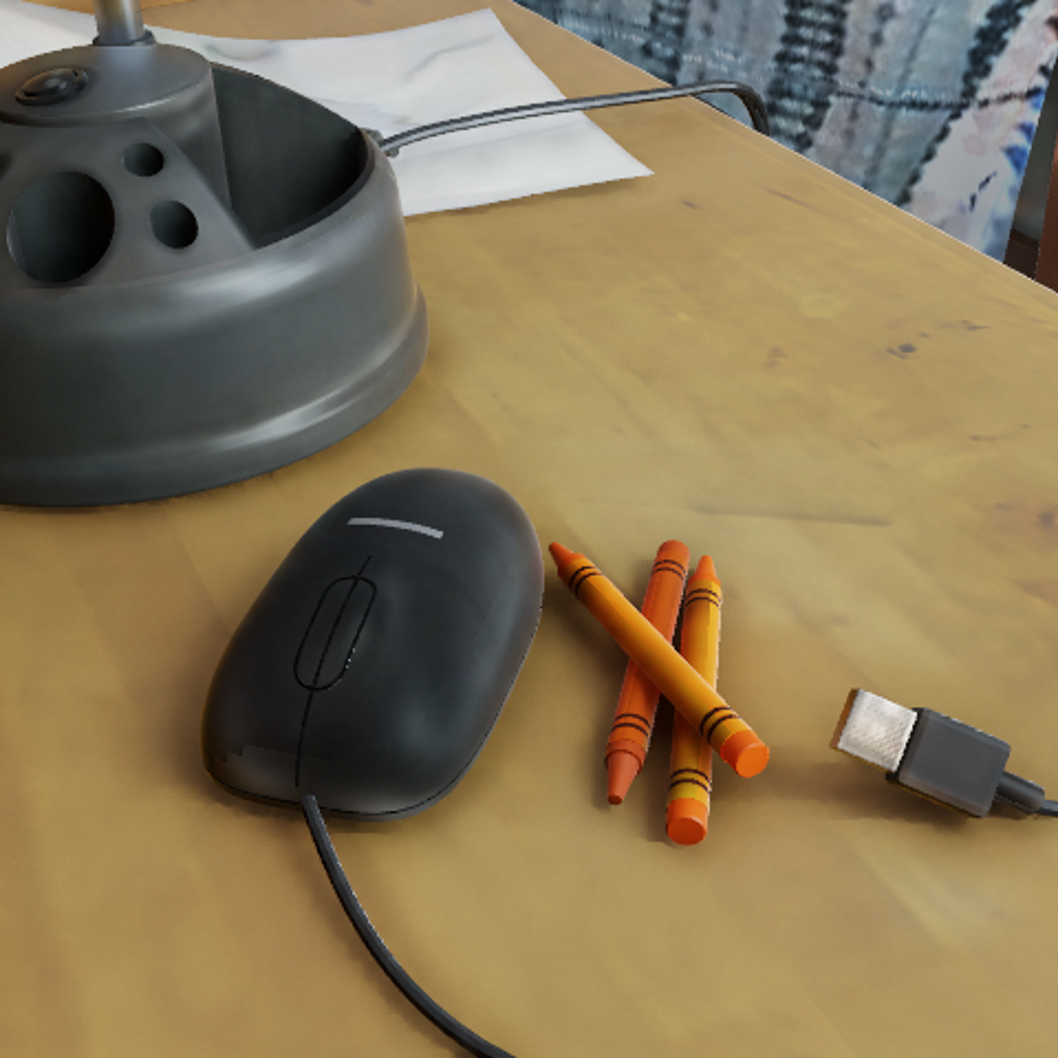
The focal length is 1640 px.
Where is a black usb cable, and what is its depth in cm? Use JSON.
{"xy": [957, 761], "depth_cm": 30.3}
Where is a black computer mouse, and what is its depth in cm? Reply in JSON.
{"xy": [386, 706], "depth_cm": 31.3}
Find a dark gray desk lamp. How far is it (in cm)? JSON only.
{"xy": [197, 283], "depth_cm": 40.7}
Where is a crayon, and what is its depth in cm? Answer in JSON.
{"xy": [691, 827], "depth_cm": 30.5}
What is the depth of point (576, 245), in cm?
54.7
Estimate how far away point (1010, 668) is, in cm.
34.5
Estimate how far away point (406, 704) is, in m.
0.31
